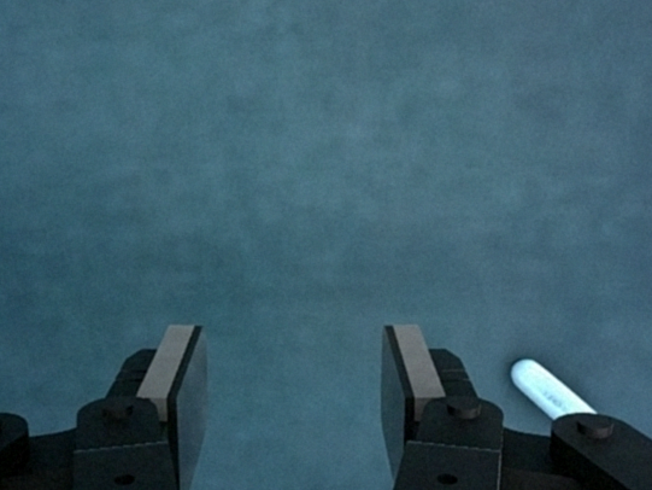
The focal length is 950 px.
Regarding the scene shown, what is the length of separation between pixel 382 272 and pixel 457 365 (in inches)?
9.65

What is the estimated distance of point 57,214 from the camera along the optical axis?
1.339ft

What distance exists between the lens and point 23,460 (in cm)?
13.6

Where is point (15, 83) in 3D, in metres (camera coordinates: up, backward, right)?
(0.067, -0.393, -0.130)

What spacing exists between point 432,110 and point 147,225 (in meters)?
0.132

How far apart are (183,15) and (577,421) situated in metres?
0.294

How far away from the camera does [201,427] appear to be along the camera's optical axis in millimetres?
182

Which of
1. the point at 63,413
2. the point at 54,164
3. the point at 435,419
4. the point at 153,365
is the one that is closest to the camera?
the point at 435,419

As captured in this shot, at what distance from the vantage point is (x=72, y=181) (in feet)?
1.328

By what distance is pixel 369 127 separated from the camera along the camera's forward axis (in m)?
0.403

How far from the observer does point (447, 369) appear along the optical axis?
173 mm

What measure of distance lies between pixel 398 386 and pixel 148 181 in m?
0.266

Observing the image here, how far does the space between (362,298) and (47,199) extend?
0.144 meters

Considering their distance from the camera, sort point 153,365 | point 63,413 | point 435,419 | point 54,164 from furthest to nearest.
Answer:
point 63,413 → point 54,164 → point 153,365 → point 435,419

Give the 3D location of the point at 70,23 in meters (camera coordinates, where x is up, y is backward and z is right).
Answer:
(0.091, -0.388, -0.106)

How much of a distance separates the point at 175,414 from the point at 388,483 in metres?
0.312

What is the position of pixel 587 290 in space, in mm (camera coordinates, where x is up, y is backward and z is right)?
(-20, -425, 117)

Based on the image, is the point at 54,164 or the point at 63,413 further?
the point at 63,413

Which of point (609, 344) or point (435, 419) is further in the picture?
point (609, 344)

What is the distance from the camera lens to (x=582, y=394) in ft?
1.437

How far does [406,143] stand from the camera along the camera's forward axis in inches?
15.96

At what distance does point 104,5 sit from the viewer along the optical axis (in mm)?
386

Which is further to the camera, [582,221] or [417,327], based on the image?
[582,221]
